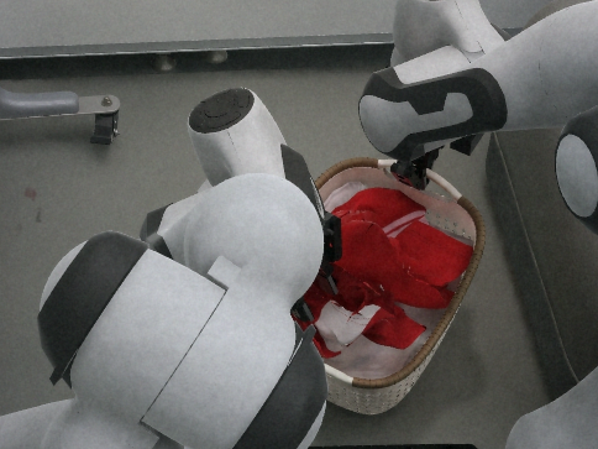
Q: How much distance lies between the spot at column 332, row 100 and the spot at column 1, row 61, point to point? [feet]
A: 1.7 feet
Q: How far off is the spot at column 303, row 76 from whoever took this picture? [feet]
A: 7.4 feet
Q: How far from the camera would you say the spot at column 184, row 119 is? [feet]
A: 7.1 feet
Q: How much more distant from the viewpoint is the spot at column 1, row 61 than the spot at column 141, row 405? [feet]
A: 4.1 feet
